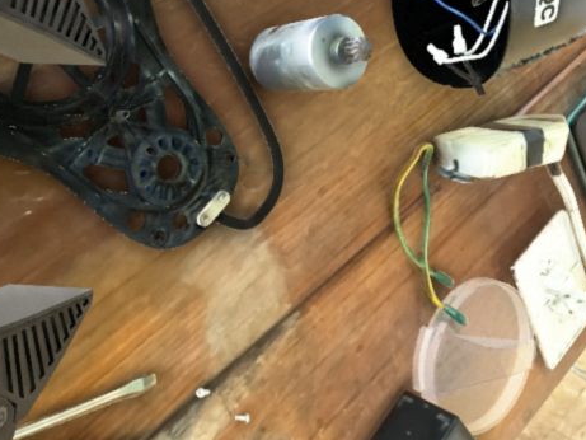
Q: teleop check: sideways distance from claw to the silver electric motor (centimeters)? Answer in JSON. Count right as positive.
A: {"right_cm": 7.3}
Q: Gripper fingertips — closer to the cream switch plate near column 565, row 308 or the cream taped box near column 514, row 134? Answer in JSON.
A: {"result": "cream taped box"}
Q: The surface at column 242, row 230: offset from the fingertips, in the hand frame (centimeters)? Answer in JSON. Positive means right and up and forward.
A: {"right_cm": 3.2, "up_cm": -2.9, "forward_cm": 14.6}
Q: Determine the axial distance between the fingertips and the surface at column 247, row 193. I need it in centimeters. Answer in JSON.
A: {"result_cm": 14.6}
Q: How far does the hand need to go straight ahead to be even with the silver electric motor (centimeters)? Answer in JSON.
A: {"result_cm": 9.2}
